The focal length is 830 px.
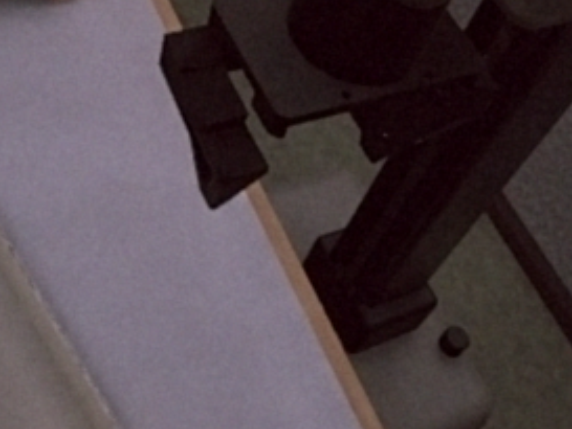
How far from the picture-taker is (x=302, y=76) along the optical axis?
1.020 feet

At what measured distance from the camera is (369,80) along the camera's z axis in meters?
0.314

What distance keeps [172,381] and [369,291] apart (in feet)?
1.804

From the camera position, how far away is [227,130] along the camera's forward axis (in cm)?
32.5

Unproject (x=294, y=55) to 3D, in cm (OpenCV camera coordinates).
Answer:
(0.3, -6.1, 31.6)

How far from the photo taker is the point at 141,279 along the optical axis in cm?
62.4

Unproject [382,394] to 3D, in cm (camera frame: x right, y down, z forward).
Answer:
(13.4, 24.9, 116.4)

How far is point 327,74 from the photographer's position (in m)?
0.314

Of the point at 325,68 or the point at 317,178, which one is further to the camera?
the point at 317,178

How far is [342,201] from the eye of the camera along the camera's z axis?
1.338m

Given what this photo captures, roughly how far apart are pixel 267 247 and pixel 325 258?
0.507 meters

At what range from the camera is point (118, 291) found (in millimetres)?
613

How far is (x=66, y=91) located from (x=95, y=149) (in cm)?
6.5

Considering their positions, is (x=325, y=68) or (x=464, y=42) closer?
(x=325, y=68)

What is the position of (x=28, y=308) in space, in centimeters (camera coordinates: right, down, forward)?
(-17.4, 6.3, 57.4)

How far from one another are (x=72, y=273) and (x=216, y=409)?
5.65 inches

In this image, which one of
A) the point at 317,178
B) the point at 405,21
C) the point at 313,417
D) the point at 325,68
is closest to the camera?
the point at 405,21

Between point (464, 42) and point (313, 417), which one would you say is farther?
point (313, 417)

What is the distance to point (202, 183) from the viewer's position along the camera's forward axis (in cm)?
38.3

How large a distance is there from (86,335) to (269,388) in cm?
13.3

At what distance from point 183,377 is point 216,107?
31.3 centimetres

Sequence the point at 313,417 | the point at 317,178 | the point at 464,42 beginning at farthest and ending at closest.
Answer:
the point at 317,178 > the point at 313,417 > the point at 464,42

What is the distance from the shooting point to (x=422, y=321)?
1.206 meters
